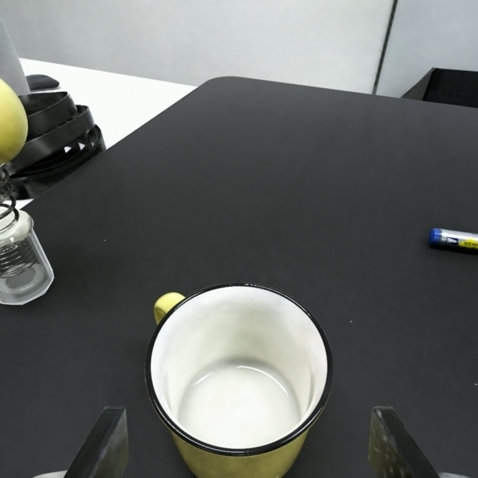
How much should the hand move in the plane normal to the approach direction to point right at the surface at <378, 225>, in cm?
right: 15.1 centimetres, then up: 2.8 centimetres
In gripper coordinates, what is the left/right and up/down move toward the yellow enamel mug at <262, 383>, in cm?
right: 1.3 centimetres, then down: 5.8 centimetres
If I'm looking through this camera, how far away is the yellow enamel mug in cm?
~25.4 centimetres
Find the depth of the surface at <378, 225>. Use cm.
~40.1 centimetres
